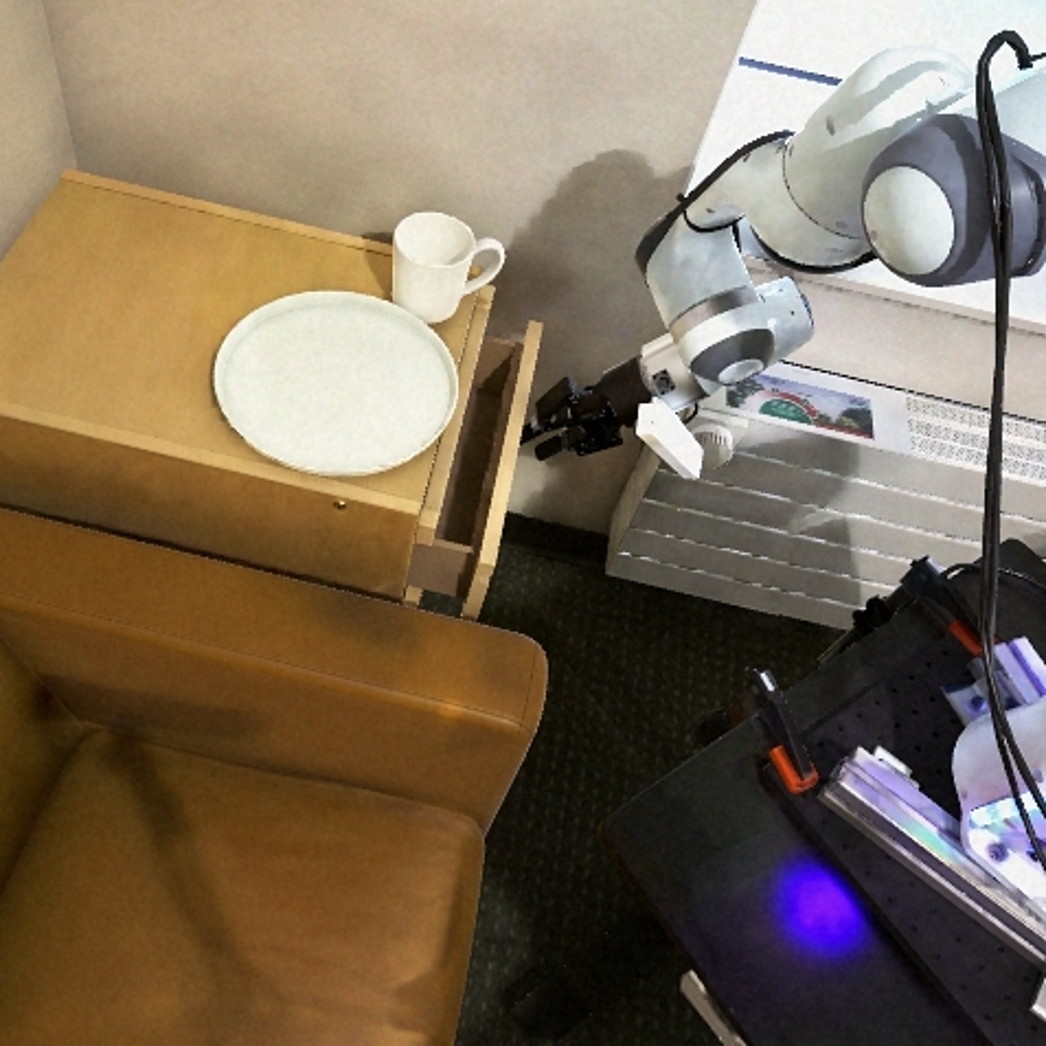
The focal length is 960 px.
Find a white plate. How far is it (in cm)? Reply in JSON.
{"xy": [273, 365], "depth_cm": 106.0}
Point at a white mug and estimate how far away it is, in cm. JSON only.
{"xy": [439, 237], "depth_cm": 111.7}
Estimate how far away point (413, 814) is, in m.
1.083
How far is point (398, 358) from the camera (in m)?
1.088
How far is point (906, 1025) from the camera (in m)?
0.752
